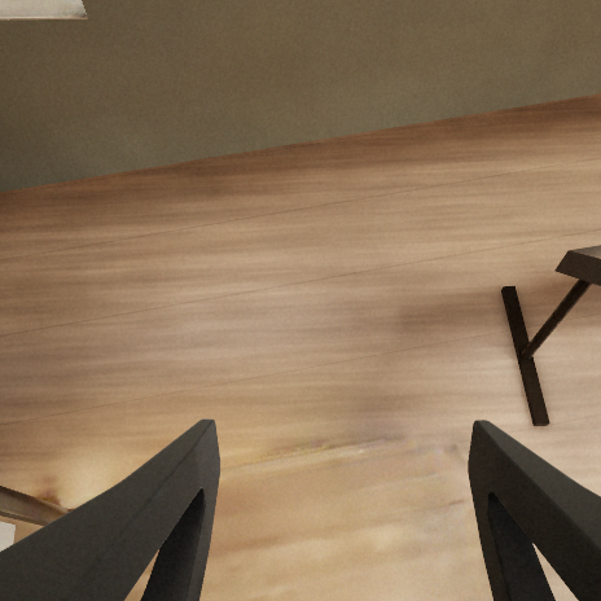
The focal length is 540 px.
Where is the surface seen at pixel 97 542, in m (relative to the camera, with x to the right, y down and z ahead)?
(-0.025, 0.030, 0.067)

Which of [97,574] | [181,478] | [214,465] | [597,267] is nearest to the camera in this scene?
[97,574]

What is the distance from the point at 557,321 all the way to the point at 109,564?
914 mm

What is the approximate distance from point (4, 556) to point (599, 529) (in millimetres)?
73

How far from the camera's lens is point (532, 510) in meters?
0.082

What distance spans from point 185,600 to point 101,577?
3.8cm

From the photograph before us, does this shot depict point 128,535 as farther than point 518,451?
No

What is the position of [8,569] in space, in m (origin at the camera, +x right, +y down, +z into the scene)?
(-0.033, 0.030, 0.062)

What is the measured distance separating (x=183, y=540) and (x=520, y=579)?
0.061 metres

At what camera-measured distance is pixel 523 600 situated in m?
0.093

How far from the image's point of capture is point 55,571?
0.061 m

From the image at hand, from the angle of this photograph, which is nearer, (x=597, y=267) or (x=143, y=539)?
(x=143, y=539)

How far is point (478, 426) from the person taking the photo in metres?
0.109

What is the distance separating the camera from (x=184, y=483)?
94 mm

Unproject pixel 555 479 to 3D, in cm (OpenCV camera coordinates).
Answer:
(3.9, 2.7, 8.2)

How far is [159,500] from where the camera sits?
8.2cm

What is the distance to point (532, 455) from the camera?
3.63 inches

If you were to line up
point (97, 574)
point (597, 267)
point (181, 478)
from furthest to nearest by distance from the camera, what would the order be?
1. point (597, 267)
2. point (181, 478)
3. point (97, 574)

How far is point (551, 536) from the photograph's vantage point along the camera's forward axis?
0.076m

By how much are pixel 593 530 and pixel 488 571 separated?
0.140 feet

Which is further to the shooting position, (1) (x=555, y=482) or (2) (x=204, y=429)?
(2) (x=204, y=429)

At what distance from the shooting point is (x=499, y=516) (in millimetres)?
102
